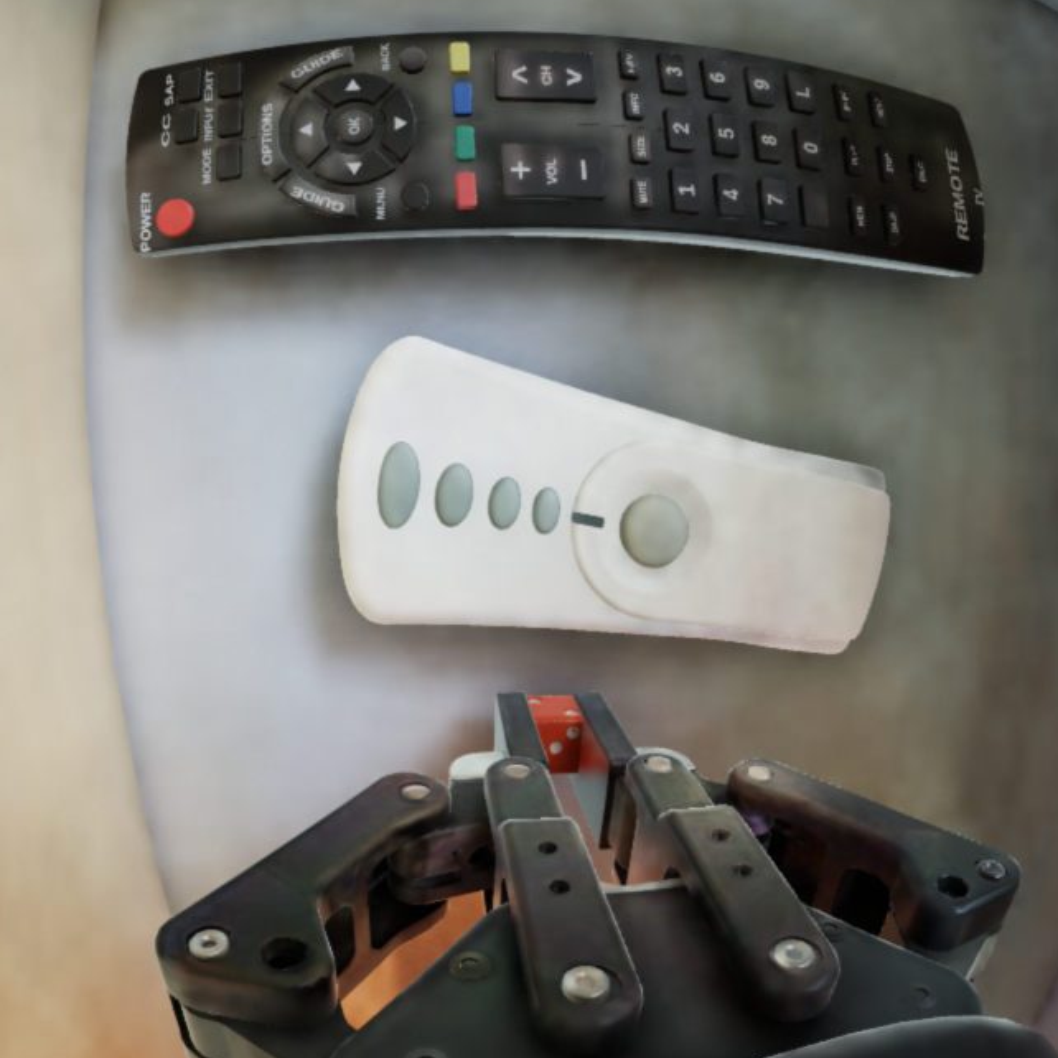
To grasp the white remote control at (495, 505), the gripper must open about 4.7 centimetres.
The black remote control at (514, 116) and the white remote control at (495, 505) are 8.4 centimetres apart.
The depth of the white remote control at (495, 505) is 13.7 centimetres.
